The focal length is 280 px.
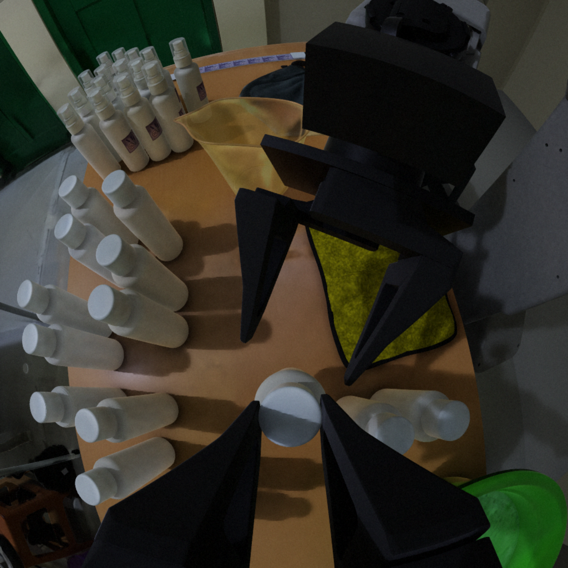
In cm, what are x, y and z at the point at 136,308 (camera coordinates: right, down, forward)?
(-11.0, 1.9, 18.8)

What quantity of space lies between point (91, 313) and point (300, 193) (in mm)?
270

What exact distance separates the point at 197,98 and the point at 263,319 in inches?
13.32

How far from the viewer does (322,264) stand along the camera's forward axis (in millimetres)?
300

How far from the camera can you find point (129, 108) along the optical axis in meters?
0.266

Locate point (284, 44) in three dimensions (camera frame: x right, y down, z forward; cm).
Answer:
(0.2, -55.8, 47.8)

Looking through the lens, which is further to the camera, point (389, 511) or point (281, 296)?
point (281, 296)

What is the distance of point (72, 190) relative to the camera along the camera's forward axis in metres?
0.198

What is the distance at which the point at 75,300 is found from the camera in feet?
0.736

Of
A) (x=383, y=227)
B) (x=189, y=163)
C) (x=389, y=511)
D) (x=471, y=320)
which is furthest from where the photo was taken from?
(x=471, y=320)

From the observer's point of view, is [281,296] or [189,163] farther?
[189,163]

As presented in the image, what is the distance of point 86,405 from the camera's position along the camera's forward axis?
7.42 inches

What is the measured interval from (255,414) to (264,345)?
7.64 inches

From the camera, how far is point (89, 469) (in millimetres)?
235

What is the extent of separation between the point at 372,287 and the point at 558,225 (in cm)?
24.8

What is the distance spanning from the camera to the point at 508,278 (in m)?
0.312

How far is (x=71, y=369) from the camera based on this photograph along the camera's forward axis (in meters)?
0.276
